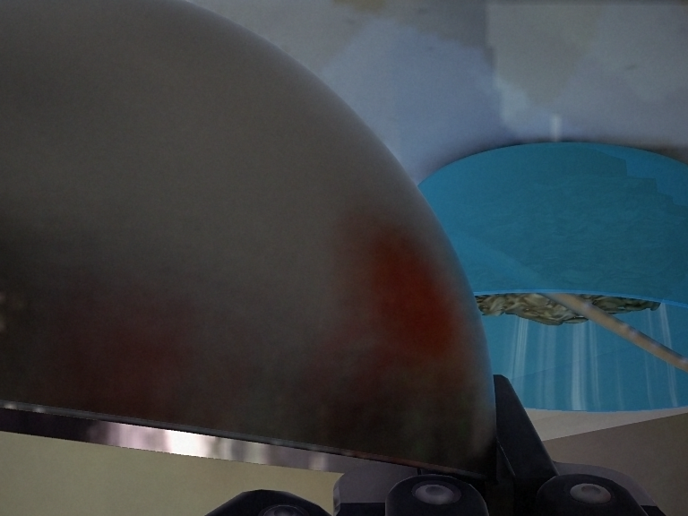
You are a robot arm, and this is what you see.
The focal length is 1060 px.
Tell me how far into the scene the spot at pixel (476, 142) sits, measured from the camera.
Roughly 11.5 in.

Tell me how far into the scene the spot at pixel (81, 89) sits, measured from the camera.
Roughly 4.4 in.

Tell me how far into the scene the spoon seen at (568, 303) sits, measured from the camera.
Roughly 12.3 in.

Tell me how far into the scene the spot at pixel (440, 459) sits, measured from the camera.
Roughly 4.7 in.

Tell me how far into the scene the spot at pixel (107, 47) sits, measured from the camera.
Roughly 4.7 in.

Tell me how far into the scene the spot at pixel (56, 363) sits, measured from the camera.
Roughly 3.8 in.

